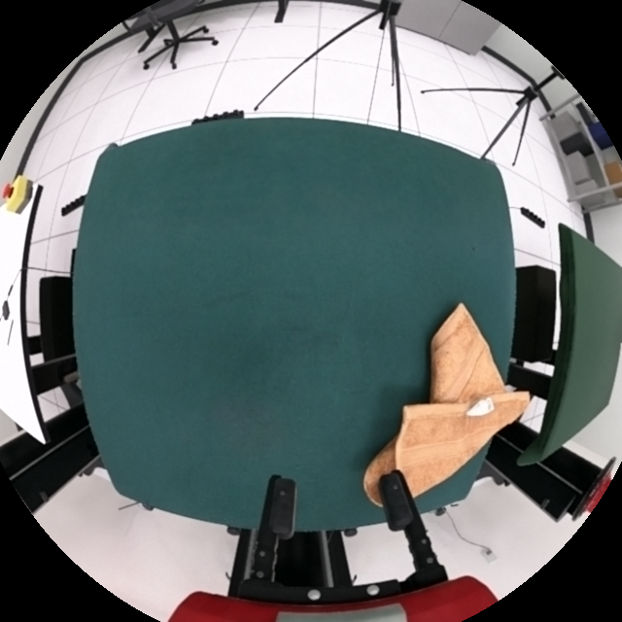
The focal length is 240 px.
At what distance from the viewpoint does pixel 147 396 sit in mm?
276

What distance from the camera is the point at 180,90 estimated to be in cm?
89.0

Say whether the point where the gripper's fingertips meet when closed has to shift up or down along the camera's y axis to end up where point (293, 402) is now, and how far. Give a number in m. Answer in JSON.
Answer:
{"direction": "down", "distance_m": 0.034}

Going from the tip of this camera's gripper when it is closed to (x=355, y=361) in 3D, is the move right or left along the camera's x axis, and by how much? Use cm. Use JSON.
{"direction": "right", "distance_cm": 4.7}

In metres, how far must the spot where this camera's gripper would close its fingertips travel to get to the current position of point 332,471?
0.254

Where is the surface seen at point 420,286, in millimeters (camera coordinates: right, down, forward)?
(144, -33, 290)

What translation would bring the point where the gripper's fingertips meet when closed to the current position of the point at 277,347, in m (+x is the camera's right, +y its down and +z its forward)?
(-0.049, -0.039, 0.184)

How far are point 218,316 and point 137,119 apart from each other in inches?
67.60

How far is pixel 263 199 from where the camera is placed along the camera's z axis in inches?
10.74

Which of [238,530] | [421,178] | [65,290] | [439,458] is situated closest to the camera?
[439,458]

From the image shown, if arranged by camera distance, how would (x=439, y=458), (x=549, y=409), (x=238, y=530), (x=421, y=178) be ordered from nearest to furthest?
(x=439, y=458)
(x=421, y=178)
(x=549, y=409)
(x=238, y=530)

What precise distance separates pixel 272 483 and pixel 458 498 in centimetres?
50.8

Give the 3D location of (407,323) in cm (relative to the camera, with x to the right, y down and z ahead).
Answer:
(12.6, 1.6, 29.2)

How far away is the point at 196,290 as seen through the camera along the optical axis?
0.274 meters

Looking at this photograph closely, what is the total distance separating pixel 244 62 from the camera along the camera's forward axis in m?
0.903

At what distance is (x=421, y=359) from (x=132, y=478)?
54.9 cm

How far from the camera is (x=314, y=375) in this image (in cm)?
28.8

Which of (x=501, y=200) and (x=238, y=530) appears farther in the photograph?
(x=238, y=530)

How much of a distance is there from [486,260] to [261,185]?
0.348 meters

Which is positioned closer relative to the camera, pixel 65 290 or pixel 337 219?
pixel 337 219

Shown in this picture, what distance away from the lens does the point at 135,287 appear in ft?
0.877

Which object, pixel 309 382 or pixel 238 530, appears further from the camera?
pixel 238 530

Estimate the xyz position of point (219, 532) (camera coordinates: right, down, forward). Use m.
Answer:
(-0.541, 1.303, 0.895)

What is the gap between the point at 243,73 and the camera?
911 millimetres

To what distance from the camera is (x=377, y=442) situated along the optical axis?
299 mm

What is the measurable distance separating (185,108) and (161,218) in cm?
136.6

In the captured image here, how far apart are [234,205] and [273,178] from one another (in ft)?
0.201
